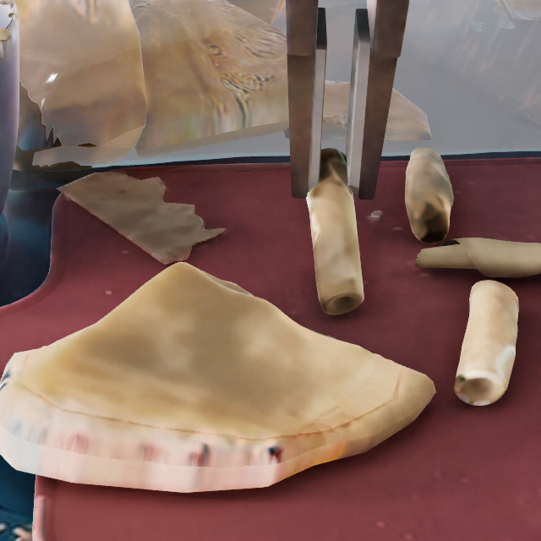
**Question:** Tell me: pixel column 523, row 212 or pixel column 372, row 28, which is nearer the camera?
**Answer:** pixel column 372, row 28

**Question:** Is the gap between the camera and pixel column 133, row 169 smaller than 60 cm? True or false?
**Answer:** true

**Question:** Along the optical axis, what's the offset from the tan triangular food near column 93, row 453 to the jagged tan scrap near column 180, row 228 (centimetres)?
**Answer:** 10.9

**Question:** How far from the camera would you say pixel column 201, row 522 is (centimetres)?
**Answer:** 29.6

